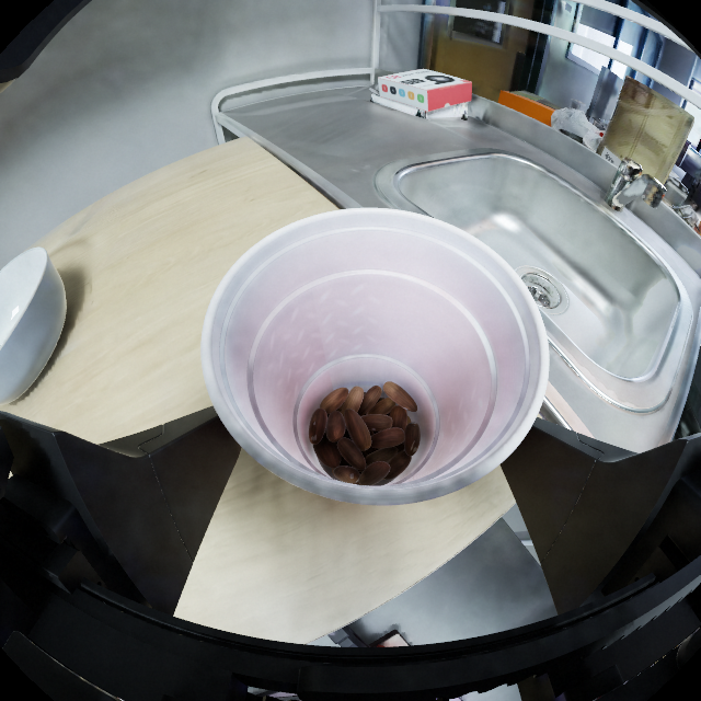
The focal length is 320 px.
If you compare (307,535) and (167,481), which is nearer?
(167,481)

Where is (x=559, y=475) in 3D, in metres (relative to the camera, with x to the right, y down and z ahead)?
(0.053, 0.032, 0.064)

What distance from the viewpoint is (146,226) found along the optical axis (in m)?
0.32

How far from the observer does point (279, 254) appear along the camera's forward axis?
0.10 metres

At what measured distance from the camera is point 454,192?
1.569 feet

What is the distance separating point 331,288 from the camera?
0.417 feet

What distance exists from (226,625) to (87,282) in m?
0.36

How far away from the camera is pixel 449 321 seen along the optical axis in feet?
0.41

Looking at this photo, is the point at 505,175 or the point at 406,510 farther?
the point at 505,175

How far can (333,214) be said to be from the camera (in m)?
0.10

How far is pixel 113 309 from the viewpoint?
0.24 metres

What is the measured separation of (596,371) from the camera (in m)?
0.21

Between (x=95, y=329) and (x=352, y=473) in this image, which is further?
(x=95, y=329)

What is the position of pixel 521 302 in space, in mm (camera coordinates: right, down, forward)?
(52, -15, 86)

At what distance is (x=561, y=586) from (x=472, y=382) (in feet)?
0.26

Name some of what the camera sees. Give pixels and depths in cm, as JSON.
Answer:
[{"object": "almond", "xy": [359, 434], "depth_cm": 15.4}]

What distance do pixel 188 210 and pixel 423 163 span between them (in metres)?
0.33

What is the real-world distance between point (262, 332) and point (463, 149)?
0.55 m
